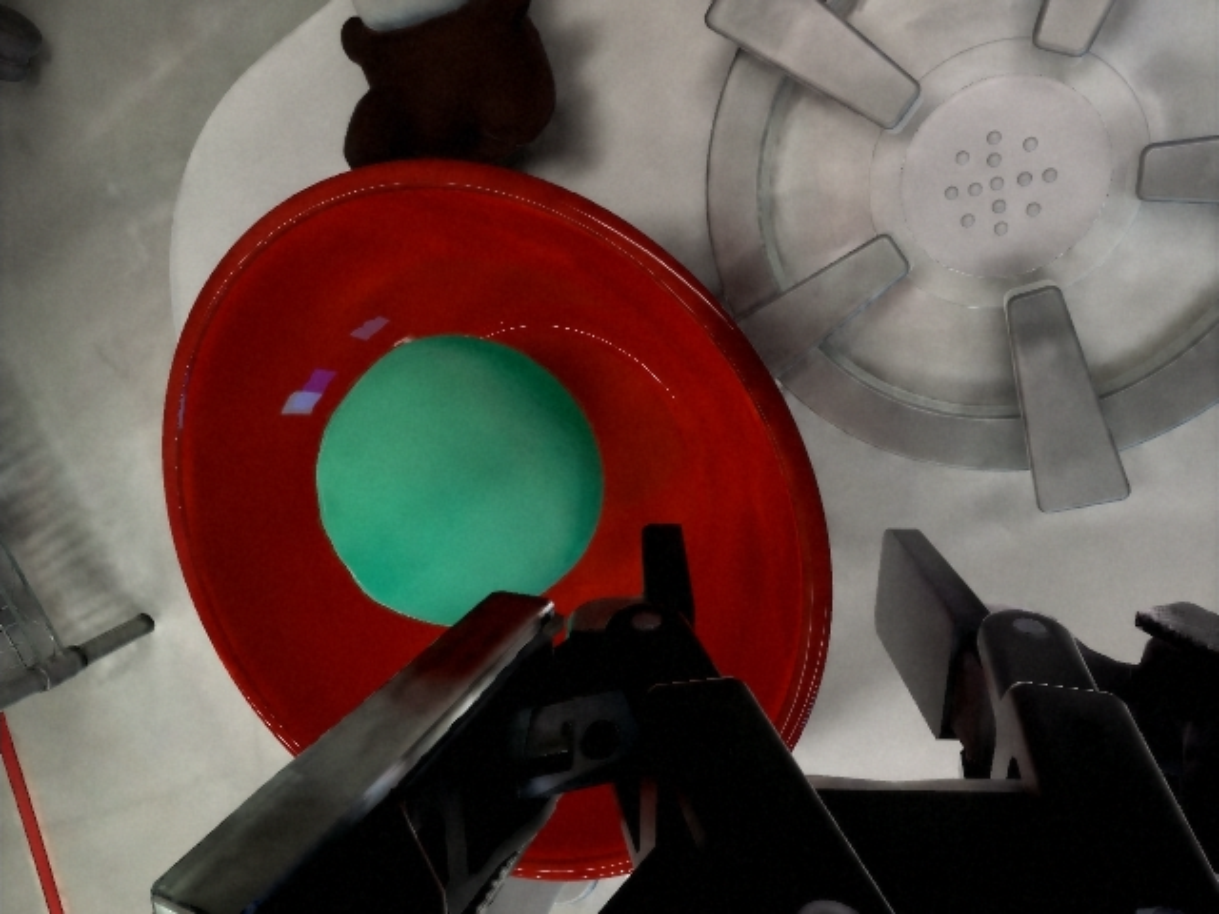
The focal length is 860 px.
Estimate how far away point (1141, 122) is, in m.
0.172
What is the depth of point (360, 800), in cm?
8.0
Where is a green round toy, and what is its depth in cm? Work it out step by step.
Pixel: (402, 476)
Endpoints: (316, 518), (593, 429)
Size in the image = sqrt((593 - 316)^2 + (518 - 429)^2) = 291 px
Physical size: about 6.3 cm
Distance from the camera = focal length * physical size / size in the image = 860 * 6.3 / 291 = 18.6 cm
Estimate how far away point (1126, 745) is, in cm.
8.7
